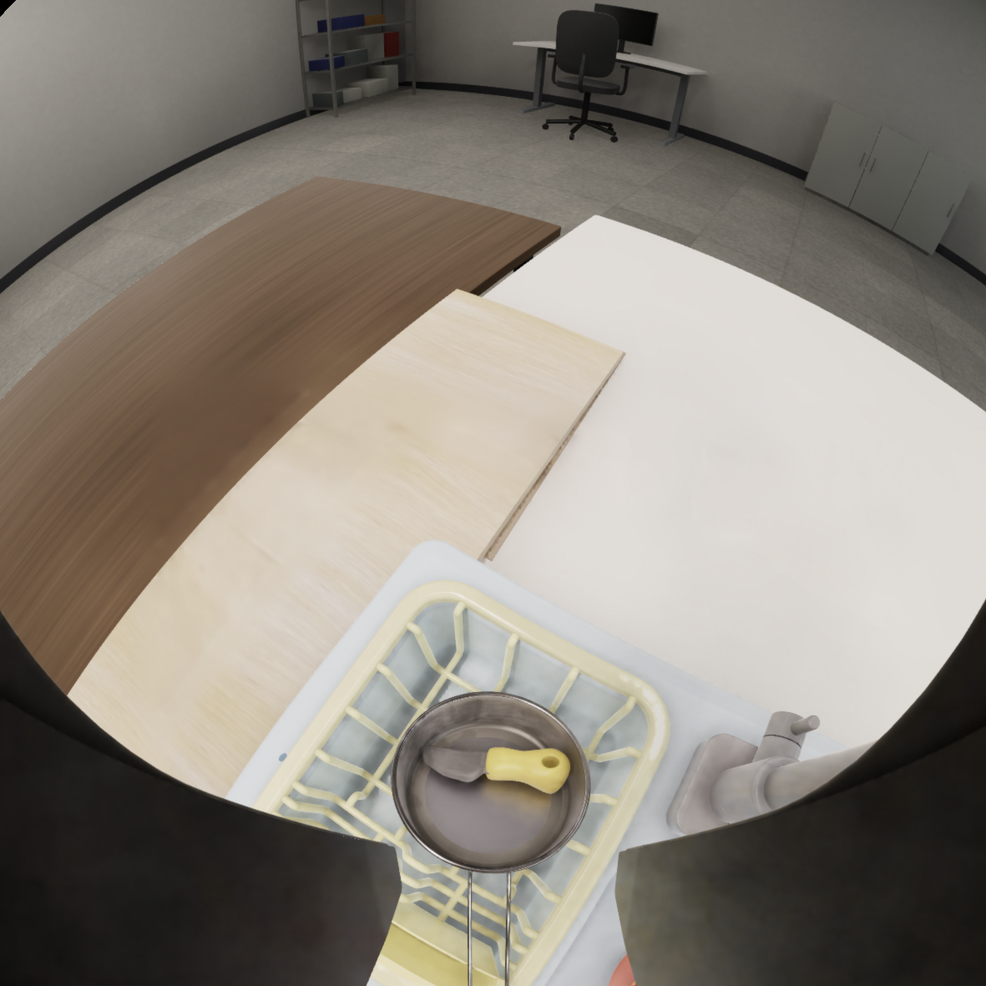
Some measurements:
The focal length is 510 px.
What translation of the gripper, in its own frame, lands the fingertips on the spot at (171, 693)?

left by 25.8 cm; down by 7.2 cm; forward by 20.6 cm

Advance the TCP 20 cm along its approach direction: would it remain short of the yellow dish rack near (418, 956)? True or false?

false

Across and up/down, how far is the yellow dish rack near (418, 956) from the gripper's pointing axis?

left by 4.9 cm; down by 14.5 cm

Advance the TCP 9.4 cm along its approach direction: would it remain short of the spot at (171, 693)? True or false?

true

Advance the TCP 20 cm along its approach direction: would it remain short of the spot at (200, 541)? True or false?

true

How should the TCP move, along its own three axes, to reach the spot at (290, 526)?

left by 18.8 cm; up by 4.4 cm; forward by 29.5 cm

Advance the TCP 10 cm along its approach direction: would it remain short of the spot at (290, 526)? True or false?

true

